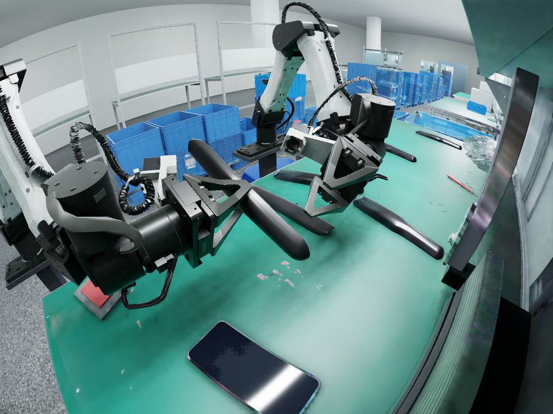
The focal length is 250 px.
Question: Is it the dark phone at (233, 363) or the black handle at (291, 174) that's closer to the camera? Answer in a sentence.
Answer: The closer one is the dark phone.

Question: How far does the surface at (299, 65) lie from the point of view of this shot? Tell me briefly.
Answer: Estimated at 52.0 cm.

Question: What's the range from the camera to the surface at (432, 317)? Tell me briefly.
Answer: 29.3 cm, roughly.

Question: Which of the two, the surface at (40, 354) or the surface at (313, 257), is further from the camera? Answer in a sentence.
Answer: The surface at (40, 354) is more distant.

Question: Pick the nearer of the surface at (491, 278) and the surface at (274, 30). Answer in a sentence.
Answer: It looks like the surface at (491, 278) is nearer.

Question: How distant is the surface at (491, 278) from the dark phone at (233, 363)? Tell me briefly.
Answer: Estimated: 32.0 cm.

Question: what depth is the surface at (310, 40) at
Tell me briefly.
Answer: About 39.0 cm from the camera.

